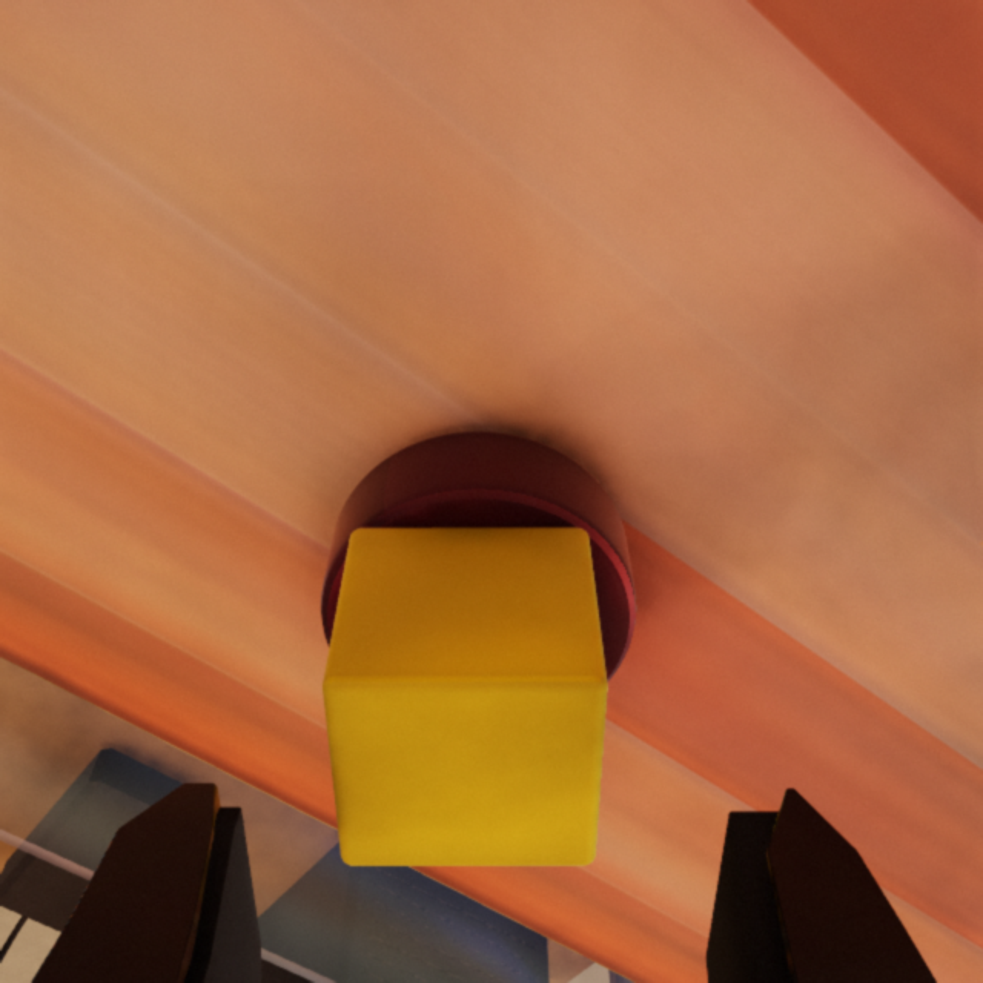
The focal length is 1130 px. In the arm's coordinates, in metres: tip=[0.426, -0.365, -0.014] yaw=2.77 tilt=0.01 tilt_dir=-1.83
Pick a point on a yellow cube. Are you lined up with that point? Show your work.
Yellow cube: at (506, 618)
Spot straight below the gripper: (483, 778)
Offset right in the image ≈ 0.003 m
Offset up in the image ≈ 0.014 m
Image right, in the arm's axes = (cos(yaw), sin(yaw)) = (cos(2.77), sin(2.77)) = (-0.932, 0.363)
Image up, in the arm's axes = (-sin(yaw), cos(yaw)) = (-0.363, -0.932)
Move = offset right * image right + offset up * image up = 0.003 * (-0.932, 0.363) + 0.014 * (-0.363, -0.932) = (-0.008, -0.012) m
Target = tip + move = (0.426, -0.365) + (-0.008, -0.012) = (0.418, -0.377) m
Distance to move = sqrt((-0.008)^2 + (-0.012)^2) = 0.014 m
Lined up (within 0.02 m)? 0.014 < 0.02, so yes
